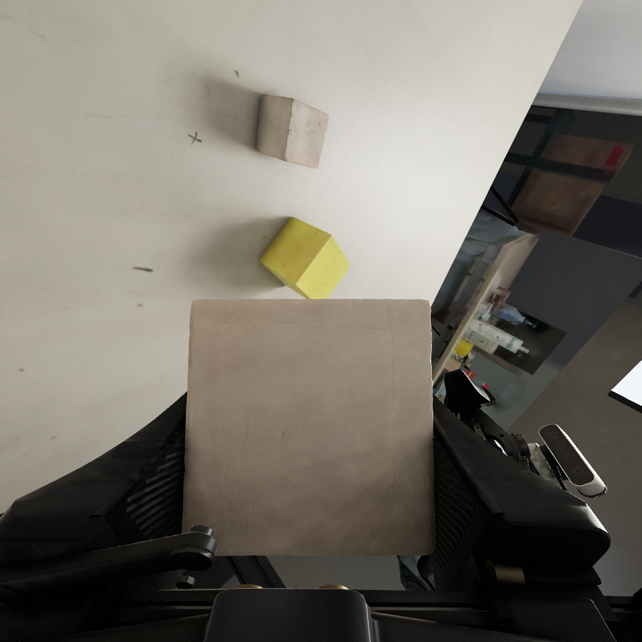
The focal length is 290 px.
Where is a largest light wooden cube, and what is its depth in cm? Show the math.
Pixel: (349, 374)
Endpoints: (308, 299), (308, 555)
Span in the image = 555 - 299 = 256 px
True span ~ 8.0 cm
Depth = focal length * true span / span in the image = 290 * 8.0 / 256 = 9.1 cm
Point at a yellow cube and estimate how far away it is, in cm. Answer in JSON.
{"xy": [311, 264], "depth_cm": 27.5}
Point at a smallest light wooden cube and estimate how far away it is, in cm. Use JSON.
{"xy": [291, 118], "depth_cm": 20.9}
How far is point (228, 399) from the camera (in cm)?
9.2
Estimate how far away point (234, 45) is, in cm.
19.5
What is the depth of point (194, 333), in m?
0.09
